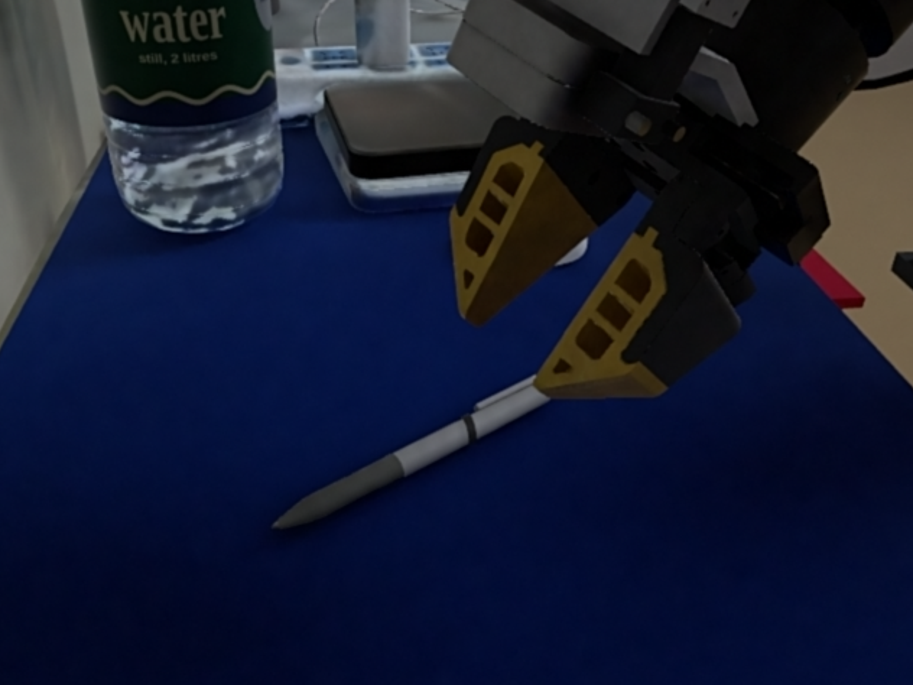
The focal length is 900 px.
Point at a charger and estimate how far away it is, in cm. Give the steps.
Pixel: (390, 12)
Opposite edges: (354, 6), (410, 4)
Size in the image = sqrt((410 - 354)^2 + (6 - 4)^2) = 56 px
Real size: about 4.1 cm
Depth = focal length * real size / size in the image = 900 * 4.1 / 56 = 65.9 cm
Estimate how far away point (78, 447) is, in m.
0.368
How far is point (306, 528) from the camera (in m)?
0.330
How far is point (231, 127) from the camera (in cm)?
49.5
